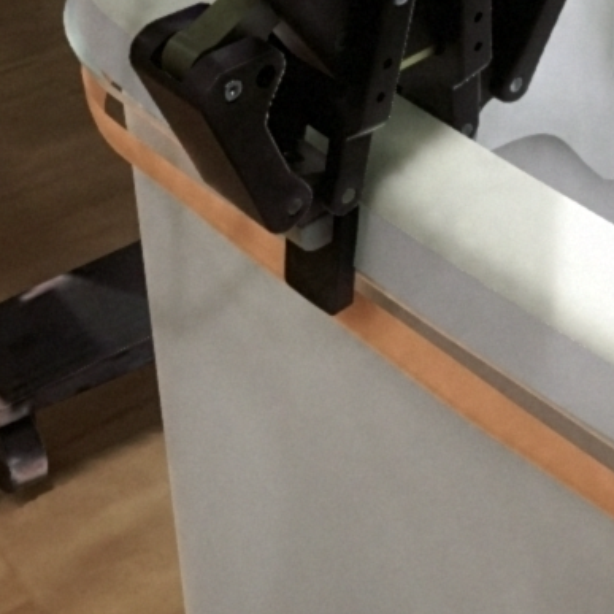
What distance is the spot at (543, 529) from the camera at?
A: 206.0 centimetres B: 94.6 centimetres C: 43.4 centimetres

C: 43.4 centimetres

Give me the depth of the spot at (289, 167).
A: 38.1 centimetres B: 18.4 centimetres C: 78.6 centimetres D: 162.3 centimetres

A: 38.1 centimetres

the spot at (245, 302) or the spot at (62, 303) nearer to camera
A: the spot at (62, 303) B: the spot at (245, 302)

B: the spot at (245, 302)

How far apart, point to point, are the spot at (62, 303) and the spot at (406, 192)?
A: 41.3 centimetres B: 66.0 centimetres

B: 66.0 centimetres

Do you think the spot at (89, 42) or the spot at (232, 167) is closer to the camera?
A: the spot at (89, 42) B: the spot at (232, 167)

B: the spot at (232, 167)

depth of the spot at (406, 192)
A: 10.2 centimetres B: 38.7 centimetres C: 19.9 centimetres D: 5.3 centimetres

B: 38.7 centimetres

